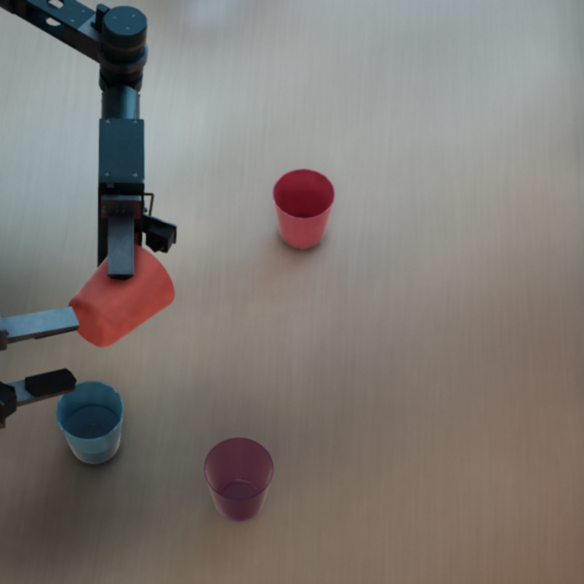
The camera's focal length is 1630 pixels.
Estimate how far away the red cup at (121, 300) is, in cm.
153.9
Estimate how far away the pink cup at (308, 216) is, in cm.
204.3
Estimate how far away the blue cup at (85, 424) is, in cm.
190.2
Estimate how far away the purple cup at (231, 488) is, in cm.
186.9
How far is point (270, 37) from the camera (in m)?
2.25
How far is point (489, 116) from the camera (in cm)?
216.7
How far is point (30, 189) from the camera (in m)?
2.12
